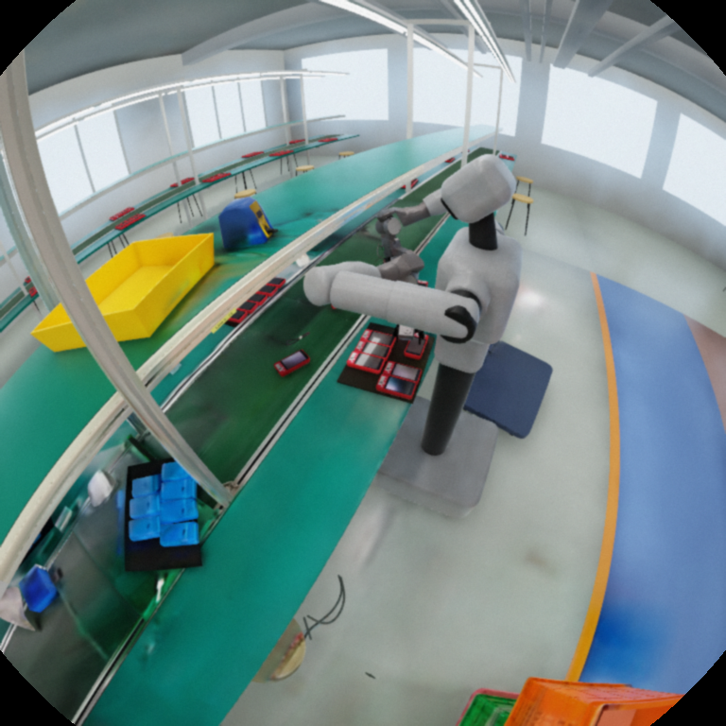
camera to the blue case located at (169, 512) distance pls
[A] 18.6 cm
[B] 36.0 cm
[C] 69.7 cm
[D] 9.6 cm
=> [C]
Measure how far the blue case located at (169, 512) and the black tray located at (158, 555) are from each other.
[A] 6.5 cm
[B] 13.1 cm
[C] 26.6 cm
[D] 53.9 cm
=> [B]
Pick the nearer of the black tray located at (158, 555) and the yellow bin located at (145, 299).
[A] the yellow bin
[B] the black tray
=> [A]
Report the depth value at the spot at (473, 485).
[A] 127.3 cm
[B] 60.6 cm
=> [A]
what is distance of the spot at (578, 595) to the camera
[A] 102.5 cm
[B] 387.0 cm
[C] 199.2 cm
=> [A]
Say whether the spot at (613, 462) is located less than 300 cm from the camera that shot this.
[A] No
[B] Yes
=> [B]
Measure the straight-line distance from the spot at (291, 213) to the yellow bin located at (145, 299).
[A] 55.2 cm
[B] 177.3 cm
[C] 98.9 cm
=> [A]
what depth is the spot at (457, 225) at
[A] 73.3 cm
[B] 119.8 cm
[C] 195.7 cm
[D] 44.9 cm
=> [C]
